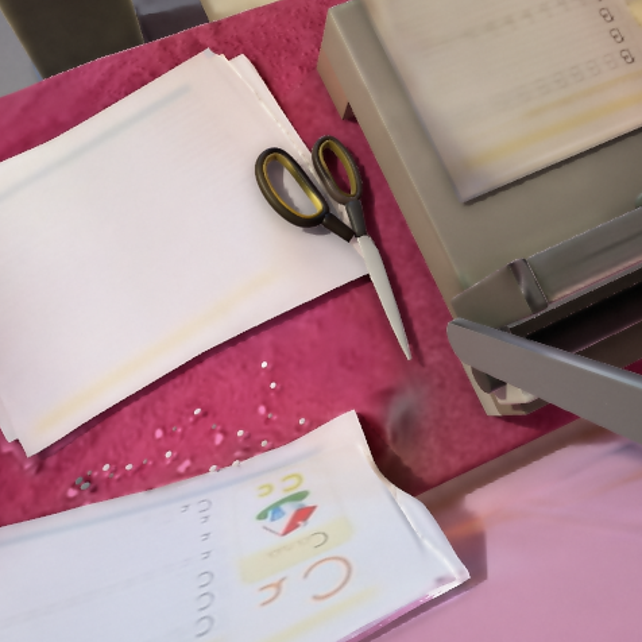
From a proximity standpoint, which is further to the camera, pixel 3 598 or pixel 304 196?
pixel 304 196

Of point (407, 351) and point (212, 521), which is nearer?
point (212, 521)

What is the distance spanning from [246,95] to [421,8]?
0.115 meters

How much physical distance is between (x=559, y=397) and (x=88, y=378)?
0.251 m

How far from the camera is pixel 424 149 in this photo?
351mm

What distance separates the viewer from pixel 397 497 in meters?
0.308

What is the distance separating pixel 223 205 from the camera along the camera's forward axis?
1.273ft

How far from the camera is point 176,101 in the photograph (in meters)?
0.397

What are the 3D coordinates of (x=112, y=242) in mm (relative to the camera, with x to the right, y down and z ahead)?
(-122, -46, 378)

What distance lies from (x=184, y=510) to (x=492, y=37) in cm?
30.8

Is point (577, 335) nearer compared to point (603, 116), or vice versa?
point (577, 335)

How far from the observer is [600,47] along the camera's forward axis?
1.203 ft

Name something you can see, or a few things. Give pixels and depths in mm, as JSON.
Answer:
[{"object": "grey machine", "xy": [567, 271], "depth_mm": 267}]

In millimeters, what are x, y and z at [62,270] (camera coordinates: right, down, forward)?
(-149, -29, 372)

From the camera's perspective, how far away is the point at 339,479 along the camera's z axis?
1.094ft

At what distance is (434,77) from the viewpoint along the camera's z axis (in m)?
0.353

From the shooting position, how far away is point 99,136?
1.278ft

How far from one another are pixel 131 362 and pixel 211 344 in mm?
46
